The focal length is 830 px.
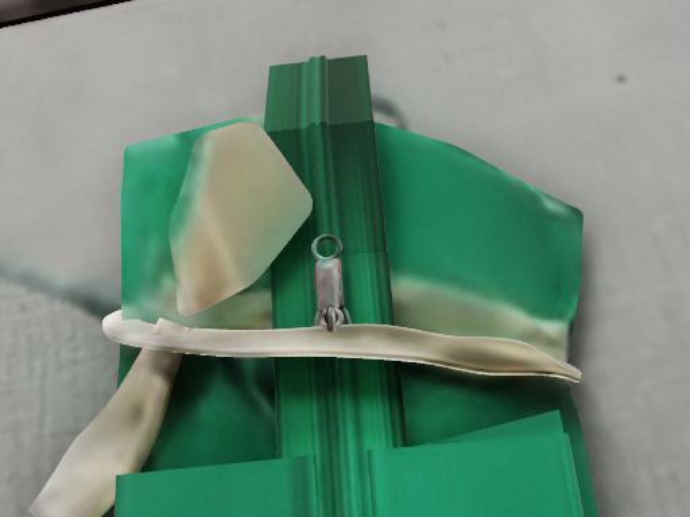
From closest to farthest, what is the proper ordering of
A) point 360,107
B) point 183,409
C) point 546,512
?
point 546,512 < point 183,409 < point 360,107

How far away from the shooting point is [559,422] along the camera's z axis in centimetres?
15.8

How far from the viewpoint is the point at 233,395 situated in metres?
0.169

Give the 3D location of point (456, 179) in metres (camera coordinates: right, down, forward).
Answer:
(0.026, -0.018, 0.193)

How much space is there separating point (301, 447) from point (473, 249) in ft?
0.195

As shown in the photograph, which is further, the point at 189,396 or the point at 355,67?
the point at 355,67

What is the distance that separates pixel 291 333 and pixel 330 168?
3.9cm

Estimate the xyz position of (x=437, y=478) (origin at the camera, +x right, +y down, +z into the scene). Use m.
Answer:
(0.017, 0.041, 0.154)

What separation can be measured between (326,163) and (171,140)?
0.038 meters

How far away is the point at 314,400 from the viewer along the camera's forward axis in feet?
0.535

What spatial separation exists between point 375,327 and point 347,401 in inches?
0.61

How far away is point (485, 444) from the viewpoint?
156 millimetres

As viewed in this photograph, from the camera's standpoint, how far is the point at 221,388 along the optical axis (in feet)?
0.558

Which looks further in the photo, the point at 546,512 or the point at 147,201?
the point at 147,201

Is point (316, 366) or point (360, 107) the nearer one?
point (316, 366)

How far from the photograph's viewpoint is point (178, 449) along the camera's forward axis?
167 millimetres

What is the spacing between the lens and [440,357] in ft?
0.517

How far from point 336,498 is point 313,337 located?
30mm

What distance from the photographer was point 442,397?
0.165 metres

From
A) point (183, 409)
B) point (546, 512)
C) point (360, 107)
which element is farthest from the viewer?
point (360, 107)

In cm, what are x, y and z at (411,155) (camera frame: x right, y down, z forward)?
(1.5, -2.4, 19.2)

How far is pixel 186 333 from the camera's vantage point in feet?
0.554

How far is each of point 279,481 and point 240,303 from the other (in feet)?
0.129
